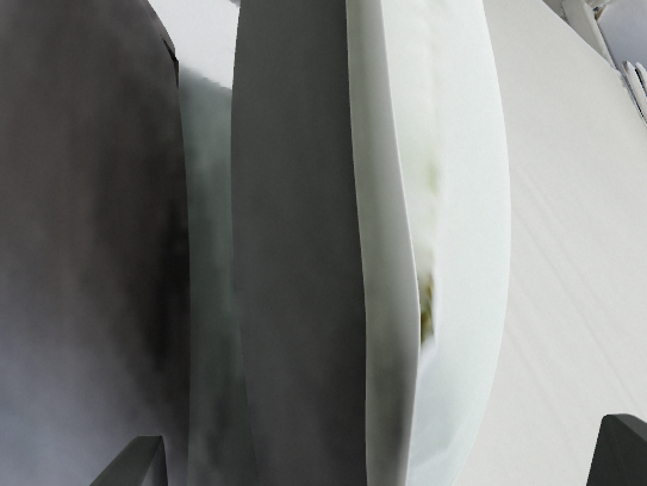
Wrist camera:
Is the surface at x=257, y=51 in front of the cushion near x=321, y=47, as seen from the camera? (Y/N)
N

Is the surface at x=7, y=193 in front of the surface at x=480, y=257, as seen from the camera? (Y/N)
N

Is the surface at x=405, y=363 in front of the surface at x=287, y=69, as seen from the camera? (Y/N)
Y

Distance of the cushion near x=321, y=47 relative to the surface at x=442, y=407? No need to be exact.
5 centimeters

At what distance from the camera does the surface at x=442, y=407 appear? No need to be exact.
9 centimeters

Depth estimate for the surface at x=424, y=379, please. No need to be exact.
8 centimeters

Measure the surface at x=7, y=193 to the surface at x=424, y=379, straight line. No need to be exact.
16 centimeters

